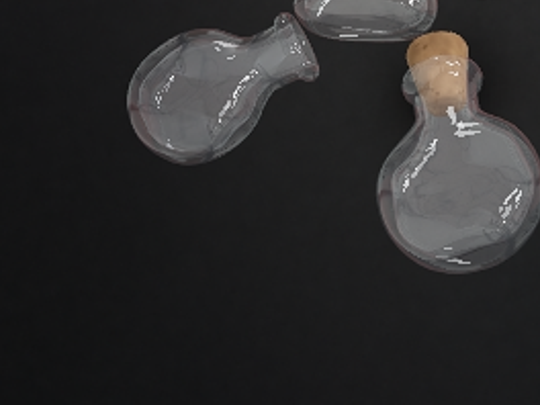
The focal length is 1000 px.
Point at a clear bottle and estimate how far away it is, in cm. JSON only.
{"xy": [436, 213], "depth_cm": 11.2}
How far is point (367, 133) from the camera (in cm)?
13.4
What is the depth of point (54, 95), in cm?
15.6
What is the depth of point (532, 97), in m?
0.129
